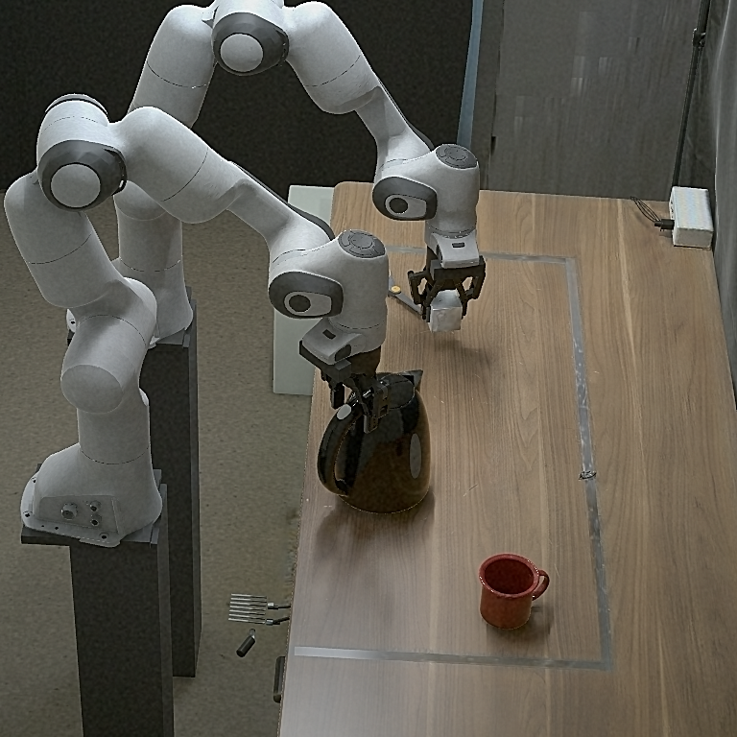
I'm wondering whether the red cup is less wide than 0.043 meters. Return a boolean. -> False
